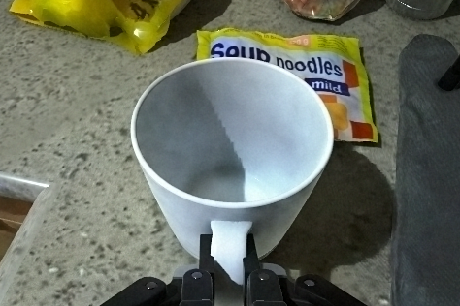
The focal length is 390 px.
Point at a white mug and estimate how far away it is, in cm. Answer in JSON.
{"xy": [225, 132], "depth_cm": 27.8}
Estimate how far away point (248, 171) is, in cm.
30.0
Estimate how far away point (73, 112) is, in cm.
34.7
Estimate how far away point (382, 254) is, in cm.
27.4
